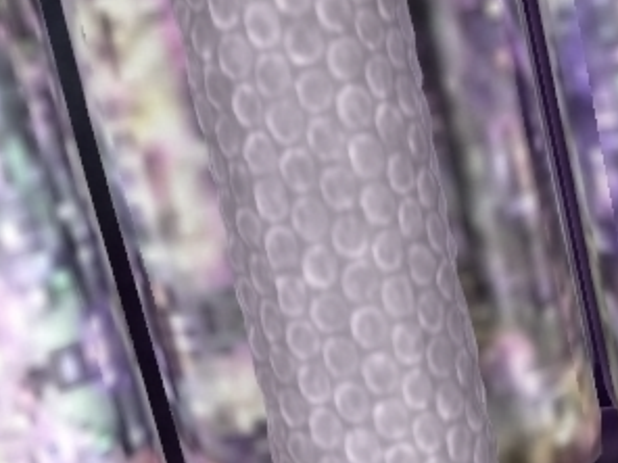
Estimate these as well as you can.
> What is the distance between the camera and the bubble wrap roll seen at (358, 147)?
41.2 cm
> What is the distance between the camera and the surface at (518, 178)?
47.5 cm
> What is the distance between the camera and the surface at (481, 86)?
46.7 cm
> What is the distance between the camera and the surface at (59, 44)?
53.6 cm
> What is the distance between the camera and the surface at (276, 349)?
42.4 cm
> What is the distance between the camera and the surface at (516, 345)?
47.9 cm
